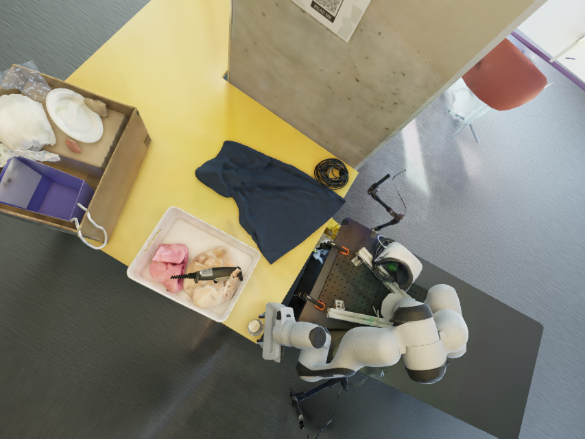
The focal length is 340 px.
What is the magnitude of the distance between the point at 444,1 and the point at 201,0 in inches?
51.07

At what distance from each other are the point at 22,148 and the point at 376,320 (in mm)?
1418

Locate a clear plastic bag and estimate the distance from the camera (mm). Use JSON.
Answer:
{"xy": [29, 79], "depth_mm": 1152}

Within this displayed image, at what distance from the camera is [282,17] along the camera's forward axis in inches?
42.45

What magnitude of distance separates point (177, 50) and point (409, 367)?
159.1 cm

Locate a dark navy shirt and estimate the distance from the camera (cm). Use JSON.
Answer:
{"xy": [290, 198], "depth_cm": 152.0}

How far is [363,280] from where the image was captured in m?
1.51

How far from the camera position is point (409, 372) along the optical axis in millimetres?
904

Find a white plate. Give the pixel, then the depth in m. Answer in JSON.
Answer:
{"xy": [71, 103], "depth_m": 1.191}

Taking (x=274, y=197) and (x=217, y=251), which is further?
(x=274, y=197)

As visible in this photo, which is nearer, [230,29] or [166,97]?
[230,29]

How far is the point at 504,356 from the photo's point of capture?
1.59 metres

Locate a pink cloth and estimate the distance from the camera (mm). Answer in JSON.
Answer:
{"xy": [166, 267], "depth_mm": 1311}

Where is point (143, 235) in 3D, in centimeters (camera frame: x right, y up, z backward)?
(-59.3, -6.4, -137.9)

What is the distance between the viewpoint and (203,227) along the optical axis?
1.36 metres

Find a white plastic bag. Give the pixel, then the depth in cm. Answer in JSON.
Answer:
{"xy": [20, 126], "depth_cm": 110.2}

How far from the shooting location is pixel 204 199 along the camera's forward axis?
1455 mm

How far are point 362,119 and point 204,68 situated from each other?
79.5 centimetres

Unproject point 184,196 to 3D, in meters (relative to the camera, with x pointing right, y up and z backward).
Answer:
(-0.454, 0.097, -1.441)

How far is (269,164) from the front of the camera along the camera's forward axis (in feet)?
5.04

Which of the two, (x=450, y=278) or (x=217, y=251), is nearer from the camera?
(x=217, y=251)

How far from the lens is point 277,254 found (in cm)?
146.2
